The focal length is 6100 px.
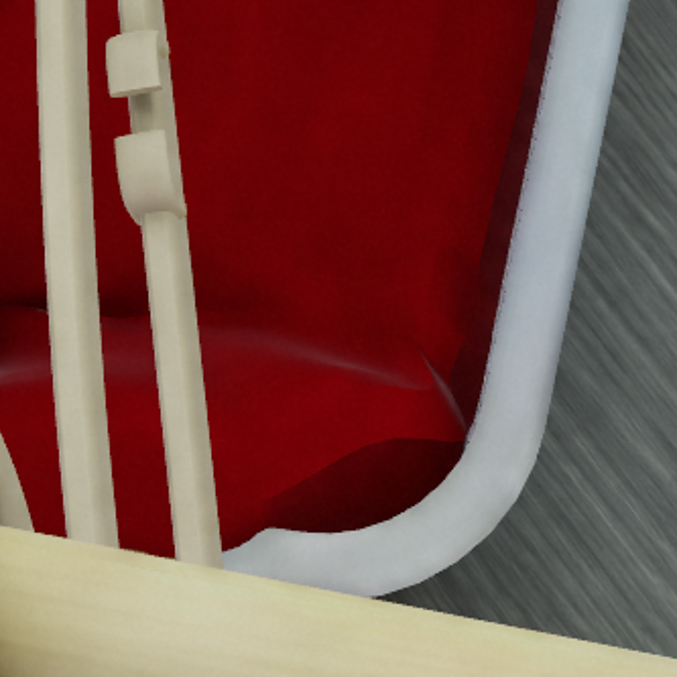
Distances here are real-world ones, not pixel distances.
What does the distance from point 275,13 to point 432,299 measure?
0.08 metres

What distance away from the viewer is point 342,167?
4.794ft

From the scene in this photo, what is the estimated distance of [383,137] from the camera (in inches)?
57.57

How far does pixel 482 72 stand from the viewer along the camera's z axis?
4.785 feet

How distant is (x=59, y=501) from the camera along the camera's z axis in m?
1.41

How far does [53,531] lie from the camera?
1408 mm

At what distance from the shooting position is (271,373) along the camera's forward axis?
1421mm

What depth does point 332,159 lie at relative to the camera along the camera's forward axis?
146.1cm

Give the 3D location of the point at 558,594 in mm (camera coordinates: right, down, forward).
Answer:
(54, 63, 1498)

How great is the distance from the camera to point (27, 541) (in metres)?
0.92

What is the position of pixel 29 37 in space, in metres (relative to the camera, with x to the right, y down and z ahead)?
(-0.073, -0.071, 1.436)

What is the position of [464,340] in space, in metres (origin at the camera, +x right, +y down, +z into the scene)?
(0.030, 0.000, 1.443)

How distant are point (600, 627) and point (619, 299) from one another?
0.08m

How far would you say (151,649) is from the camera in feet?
2.96
